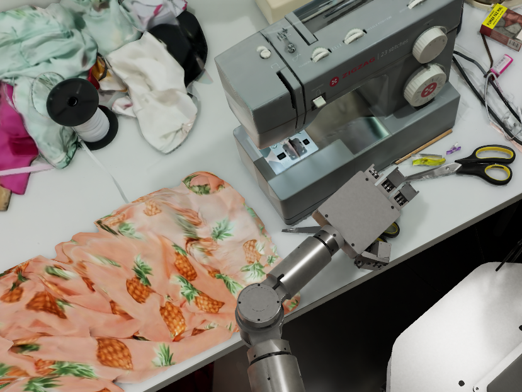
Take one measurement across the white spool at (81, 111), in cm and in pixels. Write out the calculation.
Actual span ≈ 14.0 cm
Edges: (56, 84), (110, 142)
Span in the image = √((110 − 56)² + (142 − 84)²) = 79 px
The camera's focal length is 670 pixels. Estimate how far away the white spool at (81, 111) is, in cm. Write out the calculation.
Distance from the camera = focal length × actual span / span in the image = 670 × 14.0 / 79 = 118.7 cm
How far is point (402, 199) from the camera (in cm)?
106.6
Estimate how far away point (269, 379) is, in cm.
91.5
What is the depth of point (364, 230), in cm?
102.4
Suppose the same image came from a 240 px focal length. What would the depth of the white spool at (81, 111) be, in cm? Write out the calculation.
Distance from the camera = focal length × actual span / span in the image = 240 × 14.0 / 79 = 42.5 cm
